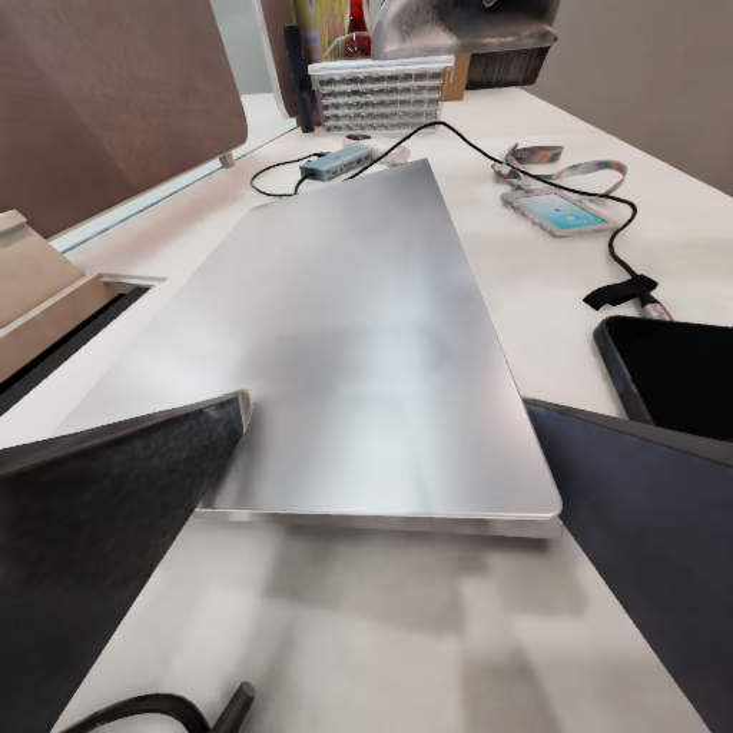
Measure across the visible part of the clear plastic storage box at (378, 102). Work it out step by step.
Real size ≈ 27.4 cm
Edge pixels: (317, 106), (443, 99)
Size in the image = sqrt((443 - 317)^2 + (106 - 99)^2) = 126 px
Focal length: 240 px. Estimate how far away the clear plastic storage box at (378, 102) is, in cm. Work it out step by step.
Depth = focal length * real size / size in the image = 240 * 27.4 / 126 = 52.2 cm
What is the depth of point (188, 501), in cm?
6.1
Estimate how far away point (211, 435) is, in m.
0.07
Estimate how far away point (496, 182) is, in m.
0.34
